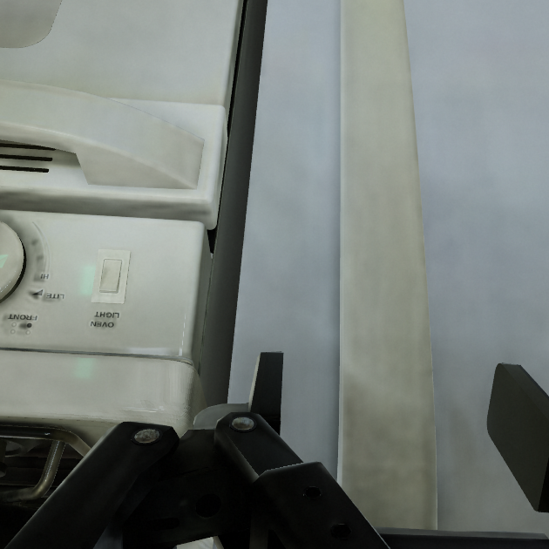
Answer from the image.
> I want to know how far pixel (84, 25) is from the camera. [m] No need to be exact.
0.42
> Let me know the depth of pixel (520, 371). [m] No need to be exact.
0.15
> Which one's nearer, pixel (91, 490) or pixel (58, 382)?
pixel (91, 490)
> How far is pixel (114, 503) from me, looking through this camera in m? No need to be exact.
0.09
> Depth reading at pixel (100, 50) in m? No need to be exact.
0.41
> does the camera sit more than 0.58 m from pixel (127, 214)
no
